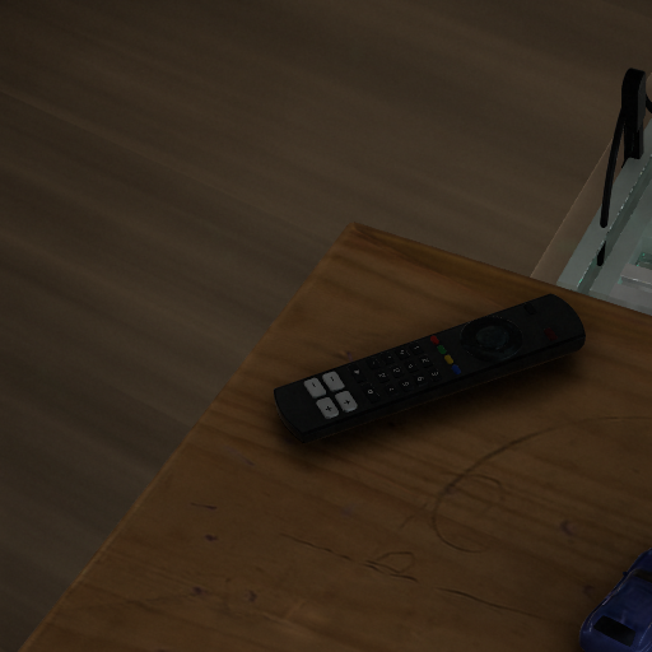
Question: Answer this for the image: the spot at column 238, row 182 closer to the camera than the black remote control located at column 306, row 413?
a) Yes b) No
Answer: b

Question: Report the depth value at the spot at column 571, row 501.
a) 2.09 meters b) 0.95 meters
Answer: b

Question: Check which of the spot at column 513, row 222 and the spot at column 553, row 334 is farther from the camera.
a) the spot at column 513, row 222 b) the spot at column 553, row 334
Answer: a

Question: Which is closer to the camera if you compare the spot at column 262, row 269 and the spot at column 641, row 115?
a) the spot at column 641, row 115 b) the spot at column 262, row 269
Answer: a

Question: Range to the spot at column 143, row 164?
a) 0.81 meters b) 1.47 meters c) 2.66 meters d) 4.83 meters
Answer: c

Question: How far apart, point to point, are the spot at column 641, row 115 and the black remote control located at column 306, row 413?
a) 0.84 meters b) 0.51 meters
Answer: b

